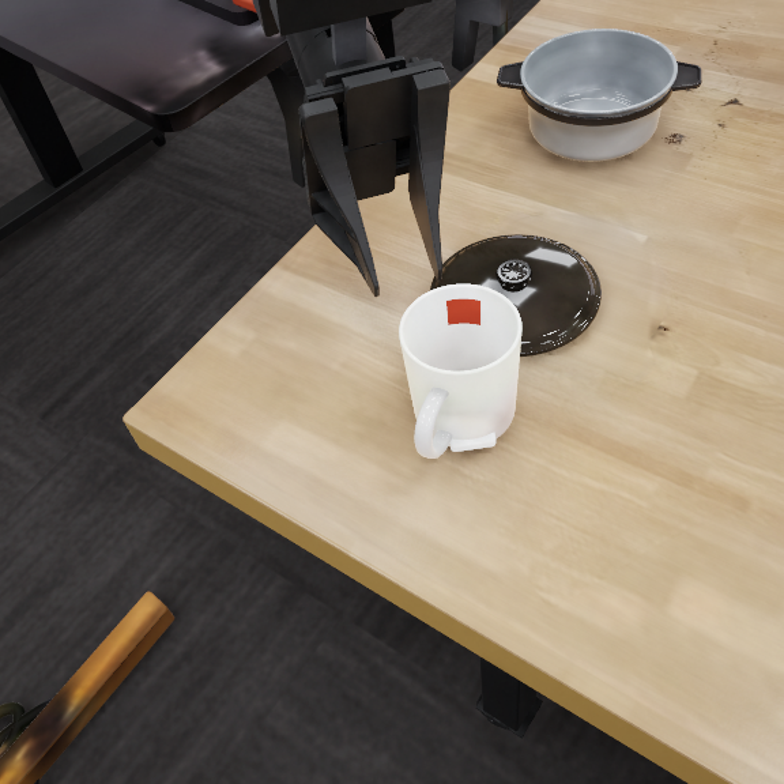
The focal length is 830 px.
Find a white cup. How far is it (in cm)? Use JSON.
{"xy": [482, 332], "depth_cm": 53.7}
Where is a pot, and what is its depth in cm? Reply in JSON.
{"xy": [565, 76], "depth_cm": 74.0}
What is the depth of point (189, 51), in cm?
73.0
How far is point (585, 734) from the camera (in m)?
1.082
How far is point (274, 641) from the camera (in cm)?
122.2
